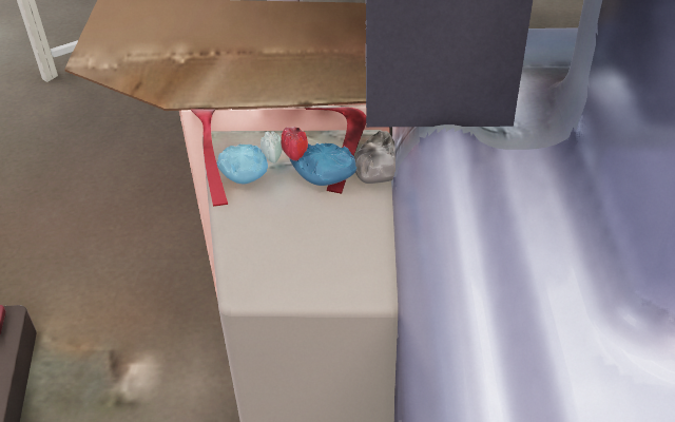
1. Need to know the nearer one: the point at x=381, y=342 or the point at x=29, y=327.
[a] the point at x=381, y=342
[b] the point at x=29, y=327
a
2. How far away does the point at x=631, y=307 sit from the point where this was shot?
[a] 81 cm
[b] 54 cm
b
3. Distance of the point at x=46, y=59 from the lens?
[a] 154 cm
[b] 81 cm
a
4. Please give distance of the point at x=631, y=307 from the point at x=29, y=327.
[a] 79 cm
[b] 40 cm
[c] 314 cm
[d] 158 cm
a
5. I'd like the distance from the camera to the point at x=484, y=378.
[a] 22 cm
[b] 48 cm
b
6. How far does the camera sit from the point at x=387, y=250?
[a] 40 cm
[b] 24 cm
[c] 67 cm
c
7. Estimate how far the point at x=381, y=342 lies from the point at x=484, y=378 in the physical scene.
[a] 11 cm
[b] 17 cm
b
